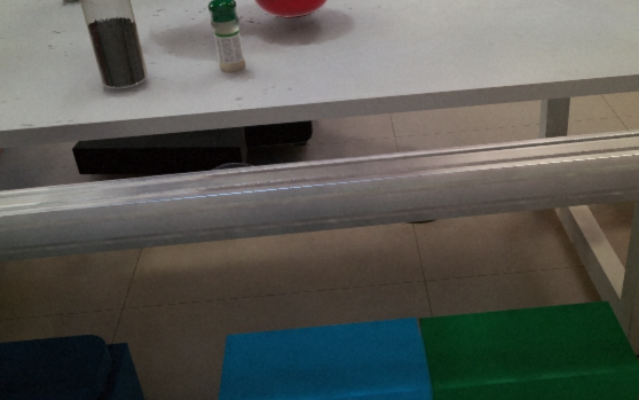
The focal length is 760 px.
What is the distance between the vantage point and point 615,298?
130.9 cm

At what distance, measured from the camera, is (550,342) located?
1124 millimetres

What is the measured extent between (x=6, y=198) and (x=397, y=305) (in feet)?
2.591

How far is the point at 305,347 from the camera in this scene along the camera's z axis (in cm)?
116.8

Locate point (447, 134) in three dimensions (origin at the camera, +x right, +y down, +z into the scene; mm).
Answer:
(339, -173, 1990)

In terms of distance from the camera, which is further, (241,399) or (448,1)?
(448,1)

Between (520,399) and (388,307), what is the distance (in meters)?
0.403

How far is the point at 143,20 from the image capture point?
132.5 centimetres

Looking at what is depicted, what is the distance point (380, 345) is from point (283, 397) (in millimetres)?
169

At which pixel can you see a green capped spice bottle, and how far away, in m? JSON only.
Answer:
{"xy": [225, 48], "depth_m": 1.074}

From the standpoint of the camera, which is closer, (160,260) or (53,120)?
(53,120)

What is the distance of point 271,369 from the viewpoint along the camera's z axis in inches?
44.79

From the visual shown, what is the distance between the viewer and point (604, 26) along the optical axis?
1.115 m

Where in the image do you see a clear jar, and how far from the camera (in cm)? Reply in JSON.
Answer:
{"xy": [108, 1], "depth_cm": 101.4}

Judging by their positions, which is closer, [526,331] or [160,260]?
[526,331]

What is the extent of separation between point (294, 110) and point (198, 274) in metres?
0.695

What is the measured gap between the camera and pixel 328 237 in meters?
1.657

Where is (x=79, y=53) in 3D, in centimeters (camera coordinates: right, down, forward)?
(-38.0, -23.3, 121.6)

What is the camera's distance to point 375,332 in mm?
1179
